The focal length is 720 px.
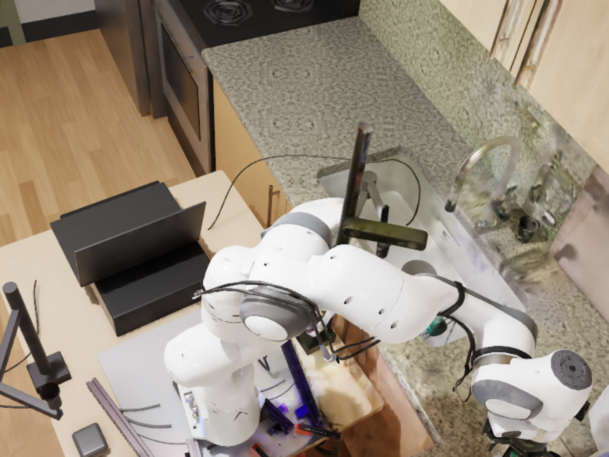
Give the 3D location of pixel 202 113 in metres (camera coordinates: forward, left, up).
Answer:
(2.706, 0.385, 0.436)

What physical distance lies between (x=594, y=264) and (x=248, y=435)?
0.95 meters

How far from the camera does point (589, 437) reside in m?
1.62

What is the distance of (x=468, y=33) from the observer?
2043mm

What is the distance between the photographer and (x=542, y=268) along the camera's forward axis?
1918mm

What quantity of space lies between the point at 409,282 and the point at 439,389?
2.218 ft

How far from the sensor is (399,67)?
95.53 inches

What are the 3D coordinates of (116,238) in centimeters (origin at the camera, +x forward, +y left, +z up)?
(166.1, 43.5, -2.3)

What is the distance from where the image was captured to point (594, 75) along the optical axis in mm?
1276

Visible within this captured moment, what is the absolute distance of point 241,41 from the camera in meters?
2.45

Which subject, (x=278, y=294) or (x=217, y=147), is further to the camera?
(x=217, y=147)

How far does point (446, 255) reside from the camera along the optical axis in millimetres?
2182

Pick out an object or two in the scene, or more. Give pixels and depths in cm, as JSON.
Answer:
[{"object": "black box", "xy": [153, 231], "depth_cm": 173.0}, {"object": "small box", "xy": [95, 443], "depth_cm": 161.0}, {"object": "dark cylindrical container", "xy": [529, 223], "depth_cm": 196.9}]

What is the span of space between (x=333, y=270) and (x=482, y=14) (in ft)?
2.53

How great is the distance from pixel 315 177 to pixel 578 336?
2.707ft

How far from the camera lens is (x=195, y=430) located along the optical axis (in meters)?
1.61

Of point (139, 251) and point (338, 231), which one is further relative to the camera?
point (139, 251)
